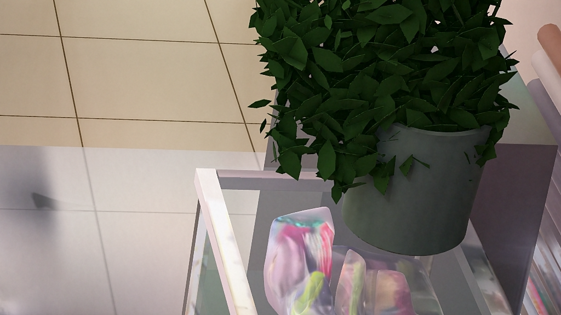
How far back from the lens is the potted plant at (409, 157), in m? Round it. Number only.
3.4
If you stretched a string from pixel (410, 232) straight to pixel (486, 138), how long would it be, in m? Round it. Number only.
0.2
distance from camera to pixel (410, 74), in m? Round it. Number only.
3.3
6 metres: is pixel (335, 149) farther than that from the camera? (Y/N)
N
